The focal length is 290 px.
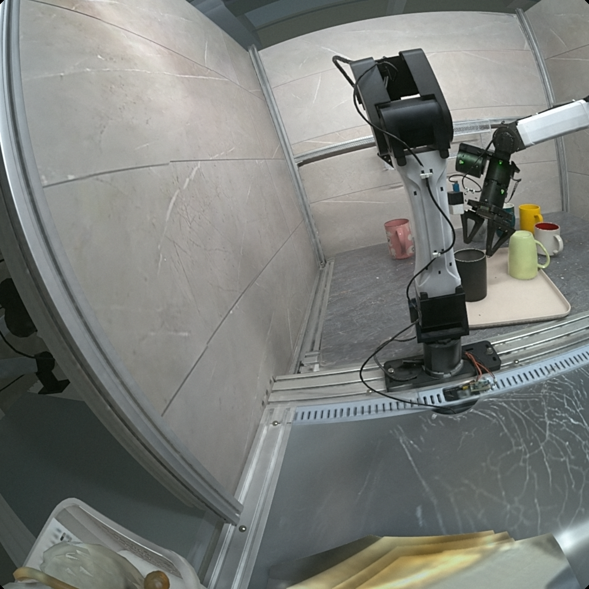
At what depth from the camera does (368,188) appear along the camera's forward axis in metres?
1.05

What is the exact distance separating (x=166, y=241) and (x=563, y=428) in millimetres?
575

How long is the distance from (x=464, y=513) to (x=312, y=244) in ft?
3.48

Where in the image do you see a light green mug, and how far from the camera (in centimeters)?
[528, 266], 51.9 centimeters

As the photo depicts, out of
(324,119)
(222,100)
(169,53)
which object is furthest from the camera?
(324,119)

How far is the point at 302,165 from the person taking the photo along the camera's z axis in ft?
3.47

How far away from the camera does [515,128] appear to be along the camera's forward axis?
1.210ft

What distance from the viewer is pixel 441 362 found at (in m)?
0.39

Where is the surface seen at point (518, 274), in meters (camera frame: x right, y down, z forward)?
(0.547, -0.049, 0.544)

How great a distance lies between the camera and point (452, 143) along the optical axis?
35.17 inches

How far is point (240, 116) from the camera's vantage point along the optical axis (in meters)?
0.66

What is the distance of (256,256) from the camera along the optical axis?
0.60 m

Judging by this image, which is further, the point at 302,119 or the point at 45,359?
the point at 302,119

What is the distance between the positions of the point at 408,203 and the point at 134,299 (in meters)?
0.34

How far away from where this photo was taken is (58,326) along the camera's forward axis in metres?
0.17

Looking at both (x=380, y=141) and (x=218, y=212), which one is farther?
(x=218, y=212)

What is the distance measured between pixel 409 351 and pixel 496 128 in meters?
1.03

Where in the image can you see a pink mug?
(401, 238)

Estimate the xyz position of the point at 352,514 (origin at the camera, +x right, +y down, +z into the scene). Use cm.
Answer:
(6.8, 25.5, 25.7)
